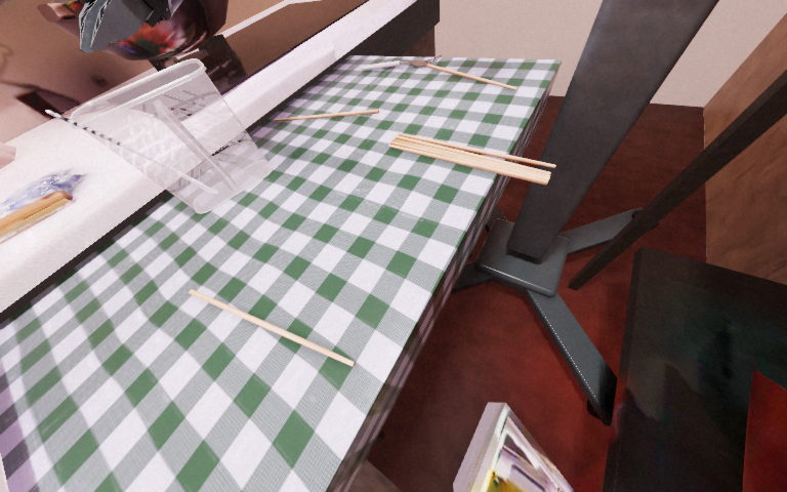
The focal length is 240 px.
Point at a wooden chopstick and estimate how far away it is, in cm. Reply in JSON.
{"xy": [514, 173], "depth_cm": 30.8}
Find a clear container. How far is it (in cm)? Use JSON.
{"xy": [229, 180], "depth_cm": 38.2}
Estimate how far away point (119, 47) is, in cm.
47.1
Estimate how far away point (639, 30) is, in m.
0.325
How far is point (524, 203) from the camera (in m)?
0.653
